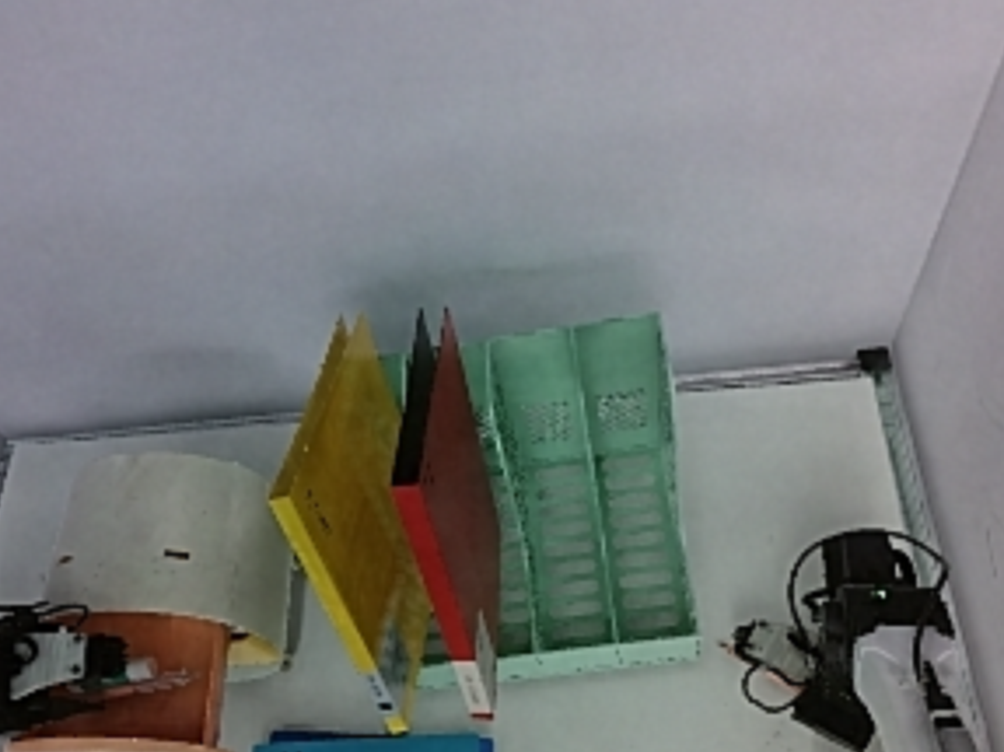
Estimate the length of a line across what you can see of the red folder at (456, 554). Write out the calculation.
Actual size ≈ 33.5 cm
Edges: (412, 361), (493, 714)
Size in pixels = √((493 - 412)² + (714 - 361)²) = 362 px
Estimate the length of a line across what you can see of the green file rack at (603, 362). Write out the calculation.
Actual size ≈ 35.1 cm
Edges: (562, 325), (602, 671)
Size in pixels = √((602 - 562)² + (671 - 325)²) = 348 px
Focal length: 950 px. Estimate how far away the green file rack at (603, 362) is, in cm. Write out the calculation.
Distance from the camera = focal length × actual size / size in pixels = 950 × 35.1 / 348 = 95.8 cm
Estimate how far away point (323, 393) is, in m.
0.801
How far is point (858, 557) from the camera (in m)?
0.769
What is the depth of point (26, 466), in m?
1.255
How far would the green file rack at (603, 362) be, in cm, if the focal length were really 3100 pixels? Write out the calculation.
Distance from the camera = focal length × actual size / size in pixels = 3100 × 35.1 / 348 = 312.7 cm
